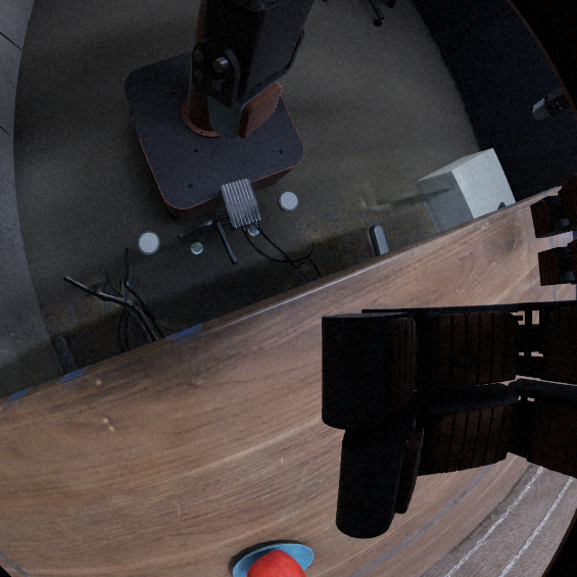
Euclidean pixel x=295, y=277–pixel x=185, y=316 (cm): 46
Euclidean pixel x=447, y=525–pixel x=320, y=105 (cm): 152
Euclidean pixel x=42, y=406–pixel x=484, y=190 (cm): 173
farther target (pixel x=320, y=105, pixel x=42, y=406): pixel x=320, y=105
